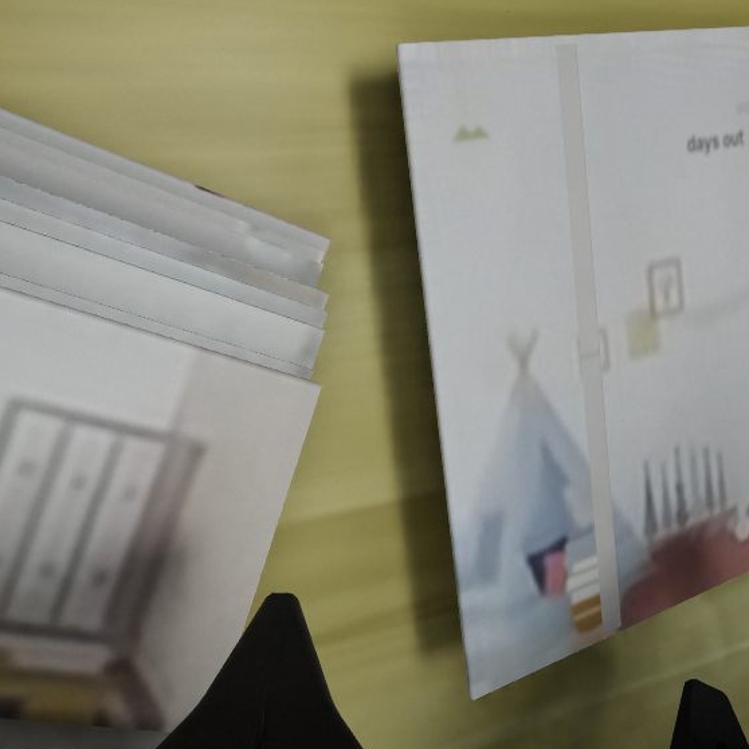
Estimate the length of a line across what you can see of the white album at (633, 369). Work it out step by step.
True size ≈ 17.6 cm
Edges: (595, 33), (661, 612)
Size in the image = sqrt((661 - 595)^2 + (612 - 33)^2) = 583 px
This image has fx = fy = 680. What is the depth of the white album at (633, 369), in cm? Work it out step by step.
Distance = focal length * true size / size in the image = 680 * 17.6 / 583 = 20.5 cm
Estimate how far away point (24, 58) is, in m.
0.16
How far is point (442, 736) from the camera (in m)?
0.22
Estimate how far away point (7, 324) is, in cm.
13.7
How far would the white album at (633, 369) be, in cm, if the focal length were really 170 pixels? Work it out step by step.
Distance = focal length * true size / size in the image = 170 * 17.6 / 583 = 5.1 cm
